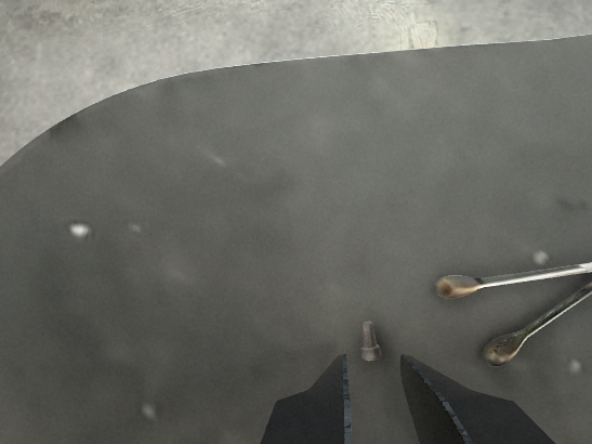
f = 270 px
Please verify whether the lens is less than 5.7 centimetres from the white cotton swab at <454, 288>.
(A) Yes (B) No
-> (B)
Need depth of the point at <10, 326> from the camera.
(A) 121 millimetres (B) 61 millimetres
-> (A)
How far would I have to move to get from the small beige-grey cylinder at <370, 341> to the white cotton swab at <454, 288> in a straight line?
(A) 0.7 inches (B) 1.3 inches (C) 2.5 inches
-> (B)
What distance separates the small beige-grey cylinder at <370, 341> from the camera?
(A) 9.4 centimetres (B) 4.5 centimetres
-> (A)
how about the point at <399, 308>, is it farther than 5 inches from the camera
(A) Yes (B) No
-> (B)
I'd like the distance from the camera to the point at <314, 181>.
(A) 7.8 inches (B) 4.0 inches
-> (B)
